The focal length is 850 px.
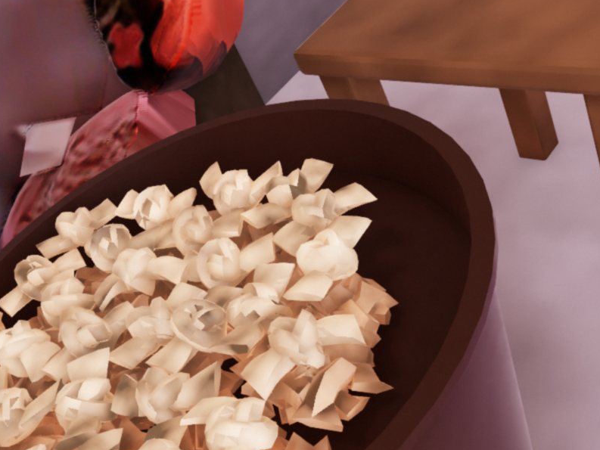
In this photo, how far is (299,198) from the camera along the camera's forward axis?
0.45 meters

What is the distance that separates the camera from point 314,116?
54.8cm

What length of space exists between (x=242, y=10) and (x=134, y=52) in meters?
0.18

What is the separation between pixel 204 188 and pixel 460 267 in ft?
0.52

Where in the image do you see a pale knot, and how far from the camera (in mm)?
(295, 186), 457 mm

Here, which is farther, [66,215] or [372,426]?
[66,215]

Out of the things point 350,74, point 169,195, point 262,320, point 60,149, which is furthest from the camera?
point 60,149

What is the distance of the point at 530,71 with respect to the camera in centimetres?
57.2

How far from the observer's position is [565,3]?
1.993 ft

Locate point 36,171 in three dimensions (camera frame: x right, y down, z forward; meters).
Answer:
(-0.313, -0.064, 1.016)

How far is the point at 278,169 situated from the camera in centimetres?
49.1

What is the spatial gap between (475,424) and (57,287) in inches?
9.44

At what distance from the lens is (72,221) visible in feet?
1.72

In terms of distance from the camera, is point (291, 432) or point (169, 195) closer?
point (291, 432)

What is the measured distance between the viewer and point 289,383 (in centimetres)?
38.9

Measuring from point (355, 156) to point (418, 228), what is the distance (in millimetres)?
78

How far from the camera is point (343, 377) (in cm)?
38.4

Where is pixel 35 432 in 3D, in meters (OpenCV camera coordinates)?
(-0.135, 0.106, 0.434)
